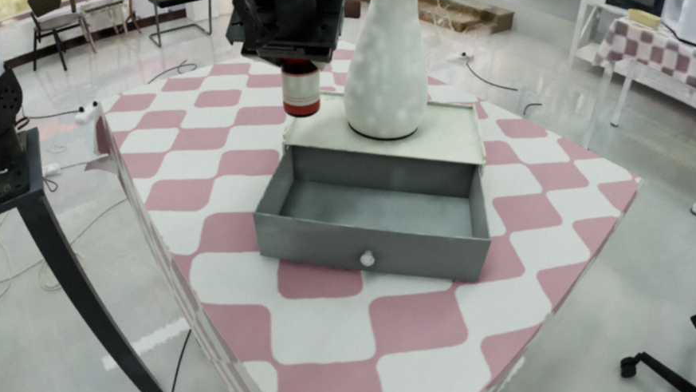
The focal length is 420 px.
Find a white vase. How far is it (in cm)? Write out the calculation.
Pixel: (391, 72)
Edges: (354, 51), (424, 53)
Span in the image = √((424 - 354)² + (53 - 51)²) = 70 px
True span ≈ 8.1 cm
Distance = focal length × true span / span in the image = 420 × 8.1 / 70 = 48.6 cm
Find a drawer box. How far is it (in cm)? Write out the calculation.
Pixel: (326, 194)
Edges: (272, 174), (483, 193)
Span in the image = √((483 - 272)² + (193 - 174)²) = 212 px
True span ≈ 24.2 cm
Distance = focal length × true span / span in the image = 420 × 24.2 / 212 = 47.9 cm
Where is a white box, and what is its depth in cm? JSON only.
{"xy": [686, 17], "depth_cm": 153.4}
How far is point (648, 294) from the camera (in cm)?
128.2
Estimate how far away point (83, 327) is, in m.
1.020
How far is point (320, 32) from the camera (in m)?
0.343
